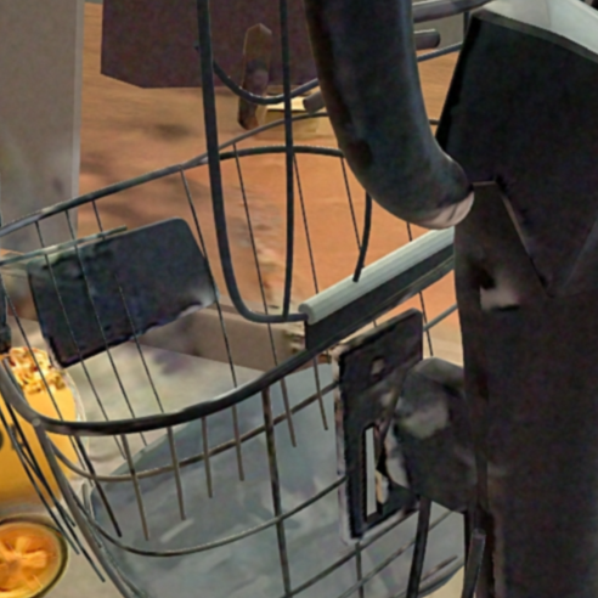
(1) Where along the depth axis is the scooter @ [582, 91], counting from the camera? No need to be exact.
Solution: Roughly 24 cm.
(2) Say the depth of the point at [297, 422]. No need to be exact.
Solution: Roughly 69 cm.
(3) The point at [580, 500] is how far from the camera? No need to be exact.
Solution: Roughly 38 cm.
(4) distance the scooter @ [582, 91] and the point at [408, 390]
No need to be exact.
Solution: Roughly 19 cm.
(5) Of the point at [408, 390] and the point at [512, 170], which is a longer way from the camera?
Solution: The point at [408, 390].
